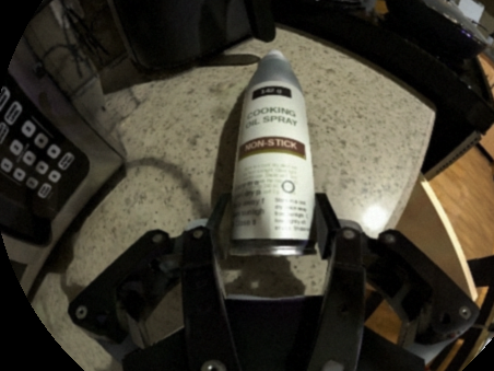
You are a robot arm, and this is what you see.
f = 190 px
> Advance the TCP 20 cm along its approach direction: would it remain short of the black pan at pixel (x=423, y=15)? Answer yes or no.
No
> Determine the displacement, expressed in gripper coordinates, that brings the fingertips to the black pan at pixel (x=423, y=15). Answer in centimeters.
24.2 cm right, 22.8 cm up, 14.1 cm forward
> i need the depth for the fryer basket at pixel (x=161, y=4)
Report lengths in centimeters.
15.1 cm
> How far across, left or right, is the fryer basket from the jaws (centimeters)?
13.5 cm left
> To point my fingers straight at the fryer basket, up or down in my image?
Up
